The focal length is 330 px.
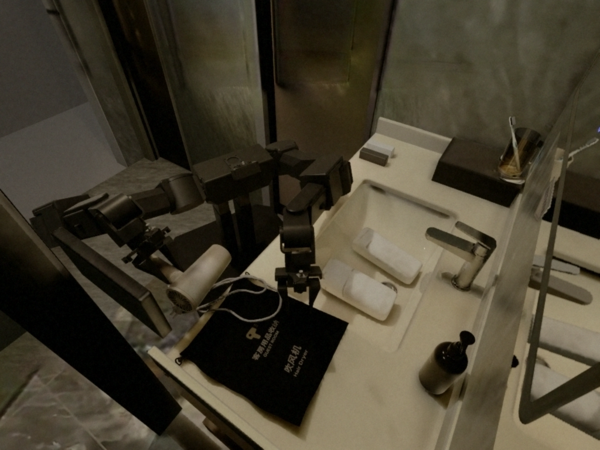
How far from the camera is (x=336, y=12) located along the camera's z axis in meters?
1.244

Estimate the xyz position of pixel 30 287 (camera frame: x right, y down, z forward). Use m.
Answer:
(-0.528, 0.123, 0.646)

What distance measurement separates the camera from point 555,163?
68.9cm

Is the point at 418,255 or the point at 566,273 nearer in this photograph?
the point at 566,273

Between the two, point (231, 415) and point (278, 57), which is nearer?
point (231, 415)

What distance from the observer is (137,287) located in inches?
14.49

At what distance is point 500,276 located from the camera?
775 millimetres

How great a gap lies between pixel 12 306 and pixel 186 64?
5.046 ft

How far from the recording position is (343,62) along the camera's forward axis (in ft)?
4.418

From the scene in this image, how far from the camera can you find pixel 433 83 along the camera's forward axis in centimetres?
114.4

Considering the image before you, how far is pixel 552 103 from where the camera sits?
0.991 m

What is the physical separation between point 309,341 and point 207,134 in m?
1.665

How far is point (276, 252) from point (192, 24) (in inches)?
51.92

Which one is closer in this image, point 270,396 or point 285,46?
point 270,396

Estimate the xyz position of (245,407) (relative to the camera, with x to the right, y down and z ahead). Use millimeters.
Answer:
(-107, 357, 646)

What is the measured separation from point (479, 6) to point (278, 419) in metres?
1.191

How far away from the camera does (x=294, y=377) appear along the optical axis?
0.683 metres
